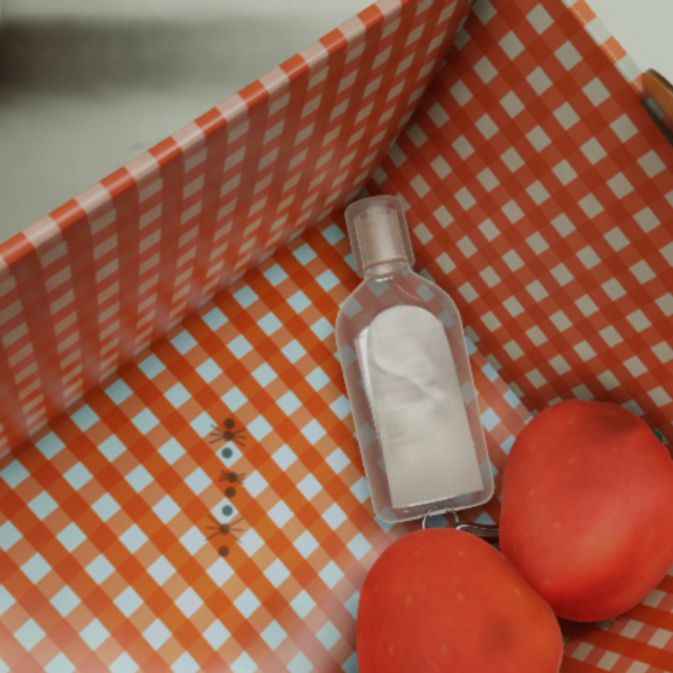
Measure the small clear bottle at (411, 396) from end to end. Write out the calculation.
Actual size ≈ 7.0 cm
Opposite edges: (385, 263), (435, 514)
Size in pixels = √((435 − 385)² + (514 − 263)²) = 256 px
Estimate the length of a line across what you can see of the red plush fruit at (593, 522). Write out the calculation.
Actual size ≈ 5.7 cm
Opposite edges: (593, 401), (593, 621)
Size in pixels = 621 − 401 = 220 px
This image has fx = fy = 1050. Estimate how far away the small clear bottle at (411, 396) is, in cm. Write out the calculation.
Depth = focal length × actual size / size in pixels = 1050 × 7.0 / 256 = 28.7 cm
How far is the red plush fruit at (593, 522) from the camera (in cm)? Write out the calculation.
Depth = focal length × actual size / size in pixels = 1050 × 5.7 / 220 = 27.2 cm
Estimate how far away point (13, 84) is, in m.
0.28
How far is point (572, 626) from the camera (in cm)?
28.9
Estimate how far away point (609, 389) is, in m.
0.29
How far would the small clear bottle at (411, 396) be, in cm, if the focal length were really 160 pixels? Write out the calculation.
Depth = focal length × actual size / size in pixels = 160 × 7.0 / 256 = 4.4 cm
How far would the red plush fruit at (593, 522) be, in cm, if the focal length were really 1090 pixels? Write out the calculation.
Depth = focal length × actual size / size in pixels = 1090 × 5.7 / 220 = 28.2 cm
